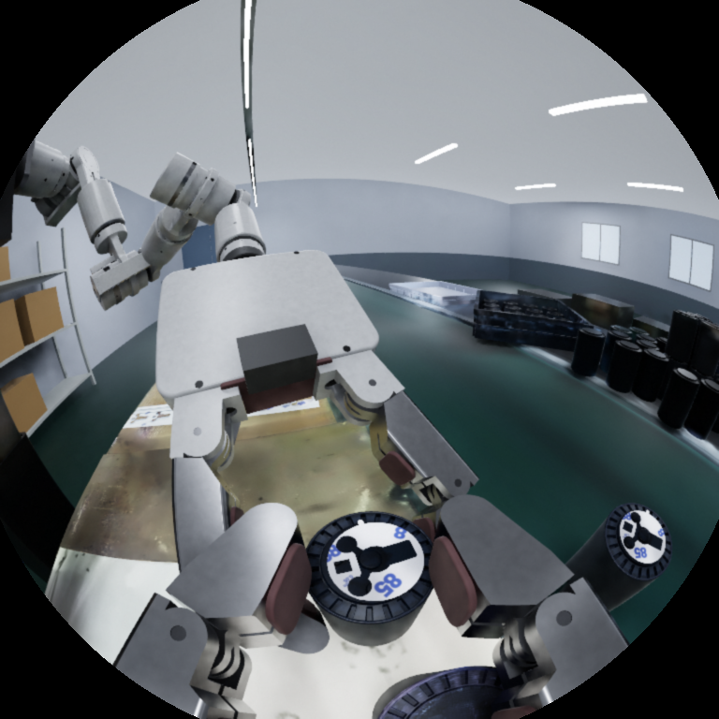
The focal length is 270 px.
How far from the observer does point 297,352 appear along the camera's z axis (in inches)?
5.45

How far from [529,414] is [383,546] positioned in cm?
33.3

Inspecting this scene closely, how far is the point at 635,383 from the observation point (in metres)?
0.310

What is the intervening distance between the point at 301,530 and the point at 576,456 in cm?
31.6

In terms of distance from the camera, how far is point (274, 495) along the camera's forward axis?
0.224m

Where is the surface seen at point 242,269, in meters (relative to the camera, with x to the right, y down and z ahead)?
(-0.099, -0.076, 0.205)

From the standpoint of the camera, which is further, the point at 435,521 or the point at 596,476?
the point at 596,476

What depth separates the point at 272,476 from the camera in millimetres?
247

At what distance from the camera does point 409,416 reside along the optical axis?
0.160m

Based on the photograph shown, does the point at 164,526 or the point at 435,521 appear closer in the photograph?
the point at 435,521

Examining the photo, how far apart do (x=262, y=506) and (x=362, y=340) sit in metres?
0.126

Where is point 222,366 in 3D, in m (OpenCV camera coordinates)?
(-0.082, 0.004, 0.148)

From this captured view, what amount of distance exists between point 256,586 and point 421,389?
39.3 centimetres

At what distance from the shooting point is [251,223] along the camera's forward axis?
0.249 meters

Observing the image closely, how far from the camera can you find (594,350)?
1.209 ft

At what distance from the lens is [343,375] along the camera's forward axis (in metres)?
0.167
